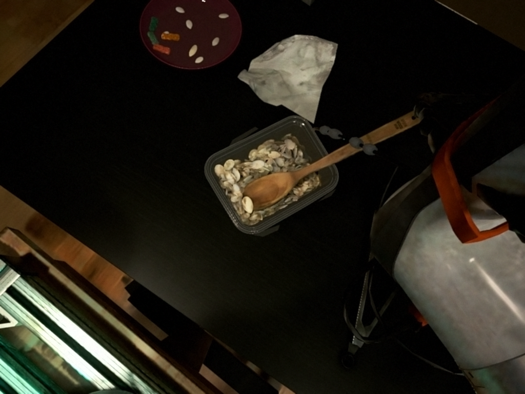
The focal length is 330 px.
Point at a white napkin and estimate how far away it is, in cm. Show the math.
Position in the image: (301, 73)
Edge pixels: (253, 59), (323, 83)
Apparent size = sqrt((323 - 253)**2 + (83 - 59)**2) = 74 px
Real size ~ 14.0 cm
Depth = focal length * real size / apparent size = 330 * 14.0 / 74 = 62.4 cm
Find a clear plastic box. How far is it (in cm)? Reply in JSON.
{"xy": [245, 147], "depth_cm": 50.8}
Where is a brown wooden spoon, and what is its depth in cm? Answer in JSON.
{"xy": [259, 192], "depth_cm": 51.8}
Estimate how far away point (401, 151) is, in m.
0.60
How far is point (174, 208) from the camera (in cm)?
53.4
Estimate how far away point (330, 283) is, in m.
0.52
